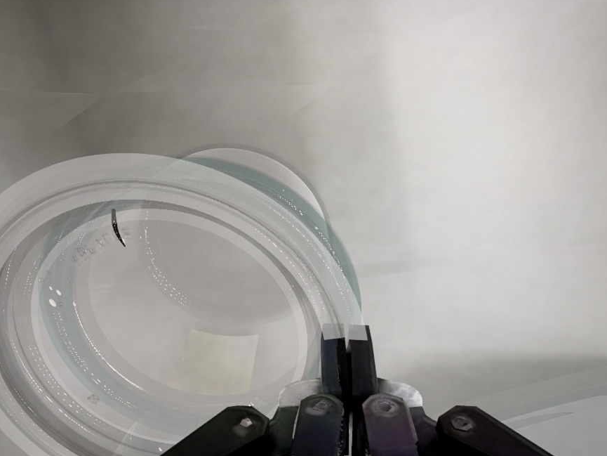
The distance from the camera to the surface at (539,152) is 26.1 centimeters.
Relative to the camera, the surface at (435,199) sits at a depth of 27.3 centimeters.
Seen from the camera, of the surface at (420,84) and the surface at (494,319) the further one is the surface at (494,319).
